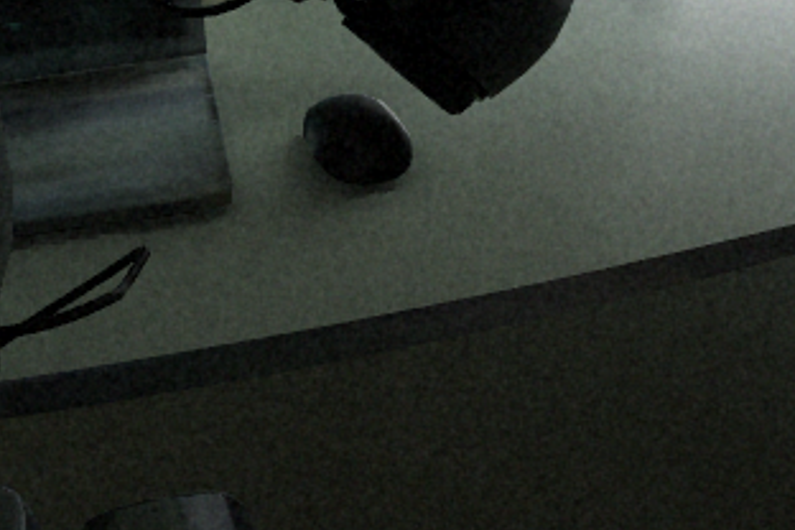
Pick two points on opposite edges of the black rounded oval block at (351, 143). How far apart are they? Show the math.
True size ≈ 5.7 cm
Endpoints: (326, 170), (386, 109)
Size in the image = √((386 − 326)² + (170 − 109)²) = 86 px
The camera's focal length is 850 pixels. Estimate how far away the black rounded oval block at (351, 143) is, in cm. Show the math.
Distance from the camera = focal length × true size / size in the image = 850 × 5.7 / 86 = 56.3 cm
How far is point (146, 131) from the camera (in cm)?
59.0
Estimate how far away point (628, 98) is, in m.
0.65
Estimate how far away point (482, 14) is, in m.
0.27
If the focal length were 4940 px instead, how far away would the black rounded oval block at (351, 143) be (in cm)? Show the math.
Distance from the camera = focal length × true size / size in the image = 4940 × 5.7 / 86 = 327.4 cm
